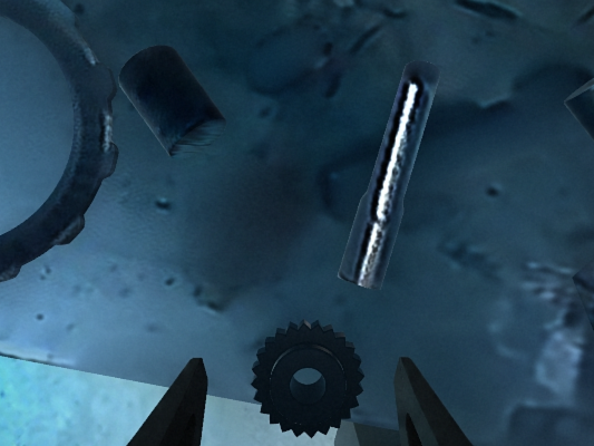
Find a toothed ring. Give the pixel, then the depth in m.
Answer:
(56, 29), 0.147 m

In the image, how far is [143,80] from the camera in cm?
12.6

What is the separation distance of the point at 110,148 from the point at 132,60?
0.036 m

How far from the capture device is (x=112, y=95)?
0.484 feet

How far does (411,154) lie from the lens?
135 millimetres

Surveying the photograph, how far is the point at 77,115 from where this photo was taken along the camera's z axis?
14.6cm

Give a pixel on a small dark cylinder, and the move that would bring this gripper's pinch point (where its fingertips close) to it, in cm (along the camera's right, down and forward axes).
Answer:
[178,105], offset (-4.0, -8.5, 0.5)

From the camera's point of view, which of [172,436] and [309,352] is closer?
[172,436]

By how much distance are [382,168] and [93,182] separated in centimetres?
10.8

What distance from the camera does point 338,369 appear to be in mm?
128

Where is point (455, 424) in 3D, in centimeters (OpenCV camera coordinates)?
(3.8, 4.8, 9.0)

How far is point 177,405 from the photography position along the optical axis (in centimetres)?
9.7

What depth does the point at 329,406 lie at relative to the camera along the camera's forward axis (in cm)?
12.7

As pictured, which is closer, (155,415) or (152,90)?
(155,415)

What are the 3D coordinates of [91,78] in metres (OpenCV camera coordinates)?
(-0.078, -0.055, 0.146)

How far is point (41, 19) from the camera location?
0.147m

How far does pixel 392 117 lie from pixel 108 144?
0.351 ft

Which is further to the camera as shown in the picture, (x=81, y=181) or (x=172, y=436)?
(x=81, y=181)

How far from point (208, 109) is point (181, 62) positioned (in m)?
0.020
